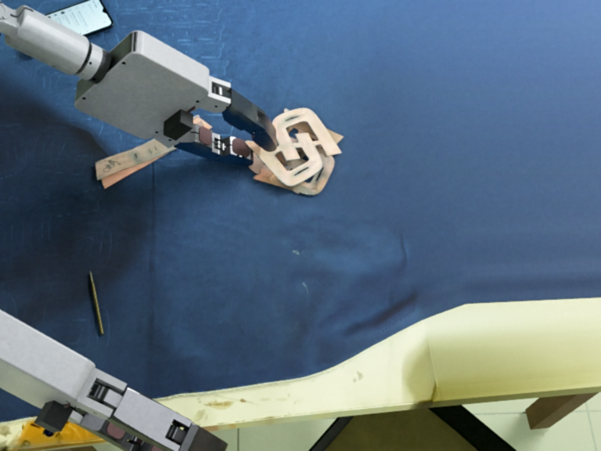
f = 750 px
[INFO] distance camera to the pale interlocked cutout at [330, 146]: 4.0 feet
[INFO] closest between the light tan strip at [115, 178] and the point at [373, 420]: the light tan strip at [115, 178]
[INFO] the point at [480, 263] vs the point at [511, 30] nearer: the point at [480, 263]
